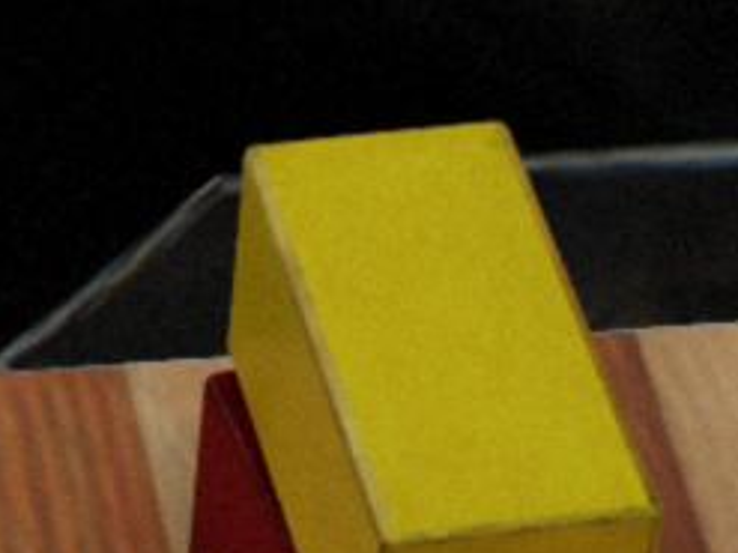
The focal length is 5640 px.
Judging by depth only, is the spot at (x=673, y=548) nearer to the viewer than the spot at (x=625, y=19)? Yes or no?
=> yes
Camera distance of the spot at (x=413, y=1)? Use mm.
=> 792 millimetres
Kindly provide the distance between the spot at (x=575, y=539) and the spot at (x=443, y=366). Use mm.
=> 25 millimetres
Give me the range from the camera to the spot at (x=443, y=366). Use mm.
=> 563 millimetres
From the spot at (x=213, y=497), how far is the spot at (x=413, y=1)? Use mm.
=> 197 millimetres
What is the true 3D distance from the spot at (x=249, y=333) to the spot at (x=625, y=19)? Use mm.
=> 228 millimetres
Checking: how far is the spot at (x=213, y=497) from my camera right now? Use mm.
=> 607 millimetres
